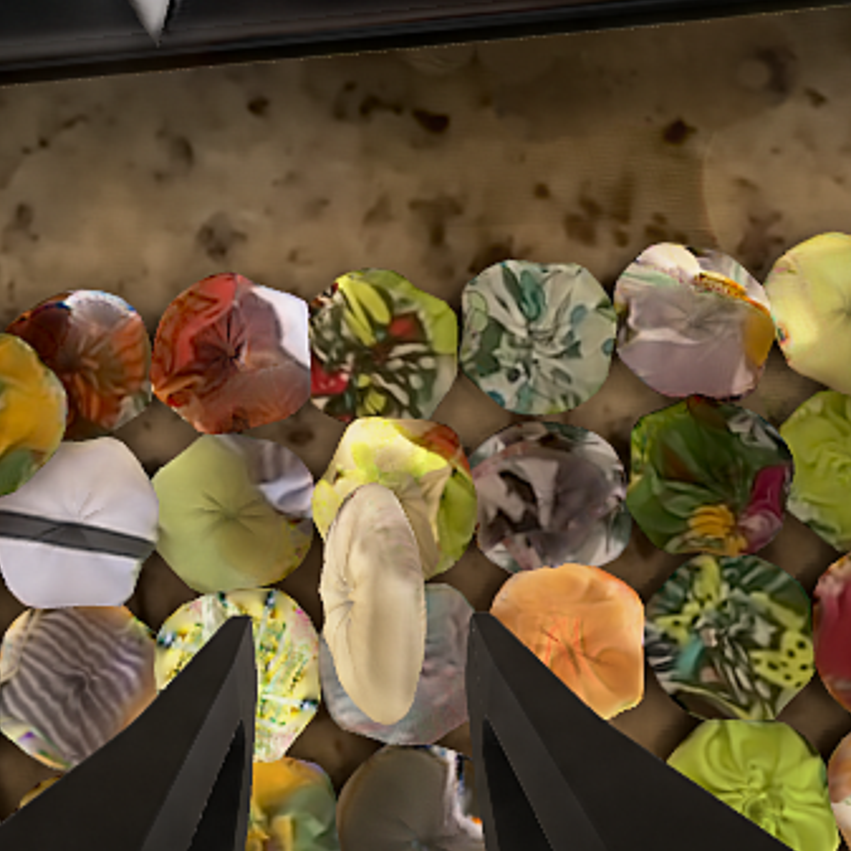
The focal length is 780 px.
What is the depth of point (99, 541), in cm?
16.9
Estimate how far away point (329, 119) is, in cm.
18.8
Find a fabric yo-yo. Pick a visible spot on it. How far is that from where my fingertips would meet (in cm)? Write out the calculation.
Where the fingertips would meet: at (360, 646), depth ~ 11.6 cm
Fabric yo-yo: at (380, 564), depth ~ 14.1 cm
Ahead = object depth - fingertip depth = 14.1 - 11.6 = 2.5 cm
Right of the fingertips ~ 0.4 cm
Down from the fingertips ~ -1.0 cm
Total distance = sqrt(ahead**2 + right**2 + down**2) = sqrt(2.5**2 + 0.4**2 + (-1.0)**2) = 2.7 cm
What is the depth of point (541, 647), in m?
0.17
